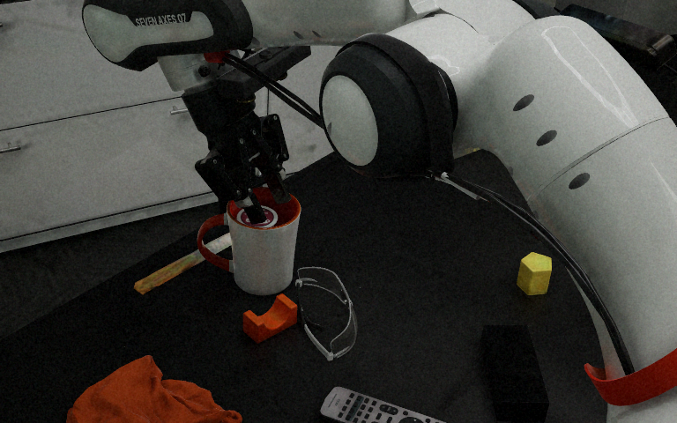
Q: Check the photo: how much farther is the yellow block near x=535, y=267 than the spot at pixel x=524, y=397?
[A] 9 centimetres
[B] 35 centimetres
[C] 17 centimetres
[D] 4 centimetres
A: C
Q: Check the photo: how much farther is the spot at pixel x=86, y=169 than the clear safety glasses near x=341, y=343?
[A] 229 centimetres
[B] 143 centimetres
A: B
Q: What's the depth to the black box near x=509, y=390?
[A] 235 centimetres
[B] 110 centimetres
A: B
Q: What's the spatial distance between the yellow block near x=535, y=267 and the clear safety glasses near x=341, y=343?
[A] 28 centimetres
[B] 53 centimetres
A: A
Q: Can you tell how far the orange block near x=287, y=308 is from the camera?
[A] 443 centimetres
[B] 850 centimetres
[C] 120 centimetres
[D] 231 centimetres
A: C
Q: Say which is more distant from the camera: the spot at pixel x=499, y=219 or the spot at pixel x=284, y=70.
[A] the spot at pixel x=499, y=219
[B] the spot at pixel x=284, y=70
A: A
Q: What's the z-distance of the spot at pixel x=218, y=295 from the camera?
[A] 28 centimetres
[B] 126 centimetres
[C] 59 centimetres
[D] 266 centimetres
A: B
